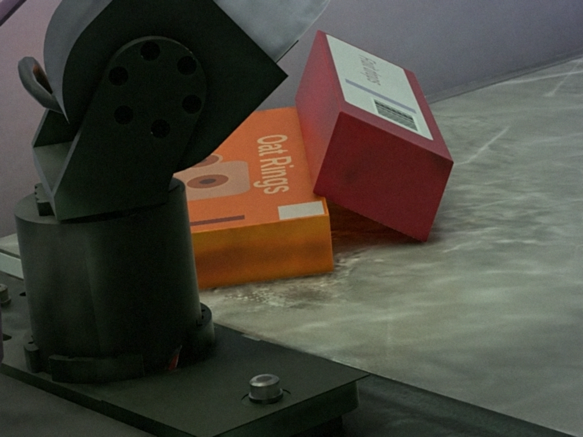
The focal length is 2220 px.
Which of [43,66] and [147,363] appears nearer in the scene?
[147,363]

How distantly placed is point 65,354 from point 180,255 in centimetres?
5.4

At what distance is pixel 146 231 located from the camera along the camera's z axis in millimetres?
773

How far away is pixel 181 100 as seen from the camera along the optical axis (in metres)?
0.75

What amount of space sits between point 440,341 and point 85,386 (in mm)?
152

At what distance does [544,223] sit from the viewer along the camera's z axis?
38.86 inches

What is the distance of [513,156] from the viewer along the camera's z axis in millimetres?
1099

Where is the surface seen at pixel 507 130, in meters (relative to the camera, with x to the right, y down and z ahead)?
(0.112, -0.046, 1.149)

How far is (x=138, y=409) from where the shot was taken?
2.453 feet

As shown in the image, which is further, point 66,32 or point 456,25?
point 456,25

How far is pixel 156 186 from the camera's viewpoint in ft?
2.48

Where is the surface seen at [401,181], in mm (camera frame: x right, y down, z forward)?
(48, -16, 970)

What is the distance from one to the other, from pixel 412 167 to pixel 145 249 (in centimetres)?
22.4

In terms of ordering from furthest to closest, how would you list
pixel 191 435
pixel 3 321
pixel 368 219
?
pixel 368 219
pixel 3 321
pixel 191 435

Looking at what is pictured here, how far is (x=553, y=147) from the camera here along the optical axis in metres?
1.11

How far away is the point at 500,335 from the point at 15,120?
1.108 ft

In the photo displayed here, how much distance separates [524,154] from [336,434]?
1.217 ft

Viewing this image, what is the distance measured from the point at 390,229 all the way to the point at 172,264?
239mm

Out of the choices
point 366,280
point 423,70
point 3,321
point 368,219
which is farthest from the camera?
point 423,70

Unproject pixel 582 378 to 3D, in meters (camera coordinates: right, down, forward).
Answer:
(0.105, 0.058, 0.804)

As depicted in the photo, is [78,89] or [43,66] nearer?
[78,89]

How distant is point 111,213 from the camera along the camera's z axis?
77.4cm

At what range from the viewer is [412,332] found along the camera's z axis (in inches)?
34.29
